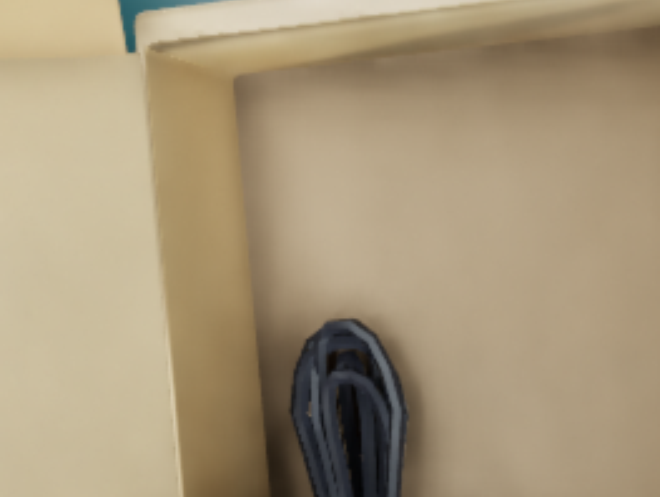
The camera is separated from point (x=480, y=463) by 228 millimeters.
From the viewpoint of this photo, point (x=324, y=56) is 216 millimeters away.
Point (x=390, y=141) appears at a camera distance of 228 millimeters.
